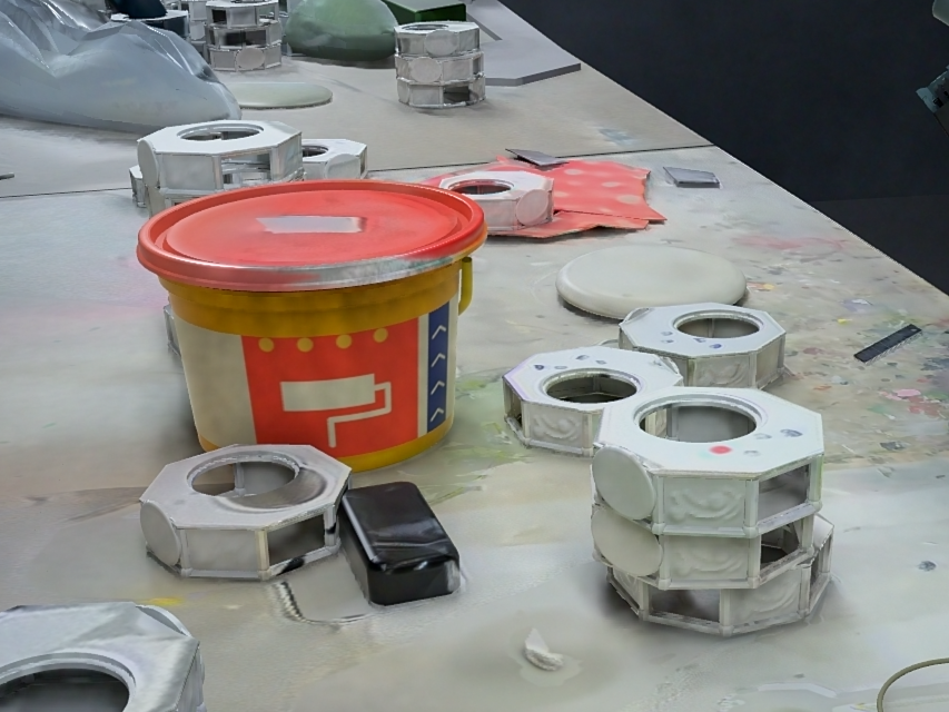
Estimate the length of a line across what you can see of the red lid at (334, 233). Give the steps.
Physical span ≈ 21.8 cm
Edges: (138, 244), (487, 226)
Apparent span = sqrt((487 - 138)^2 + (244 - 226)^2) = 349 px
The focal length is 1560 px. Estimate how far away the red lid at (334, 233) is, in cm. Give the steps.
Distance = focal length * physical span / apparent span = 1560 * 21.8 / 349 = 97.4 cm
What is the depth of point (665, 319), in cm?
120.1
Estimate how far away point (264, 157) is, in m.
1.274
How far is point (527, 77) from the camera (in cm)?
236.7
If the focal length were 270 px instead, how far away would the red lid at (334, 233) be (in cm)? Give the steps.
Distance = focal length * physical span / apparent span = 270 * 21.8 / 349 = 16.9 cm
